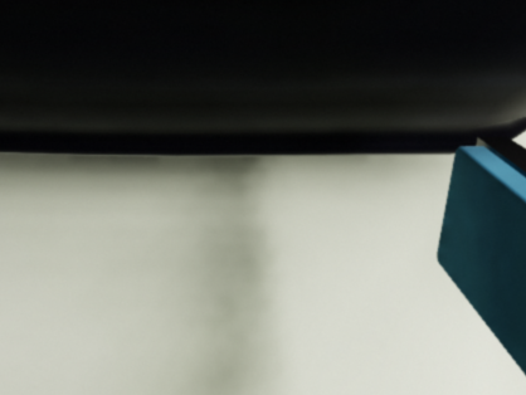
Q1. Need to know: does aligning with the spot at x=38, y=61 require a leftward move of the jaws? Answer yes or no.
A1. Yes.

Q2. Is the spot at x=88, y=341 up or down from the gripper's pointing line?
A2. Down.

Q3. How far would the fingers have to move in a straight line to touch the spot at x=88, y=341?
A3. 0.051 m.

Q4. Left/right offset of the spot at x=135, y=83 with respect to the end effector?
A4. 0.006 m left.

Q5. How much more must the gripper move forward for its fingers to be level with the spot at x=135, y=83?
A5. 0.010 m.

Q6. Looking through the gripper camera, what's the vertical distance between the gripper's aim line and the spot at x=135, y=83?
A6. 0.013 m up.

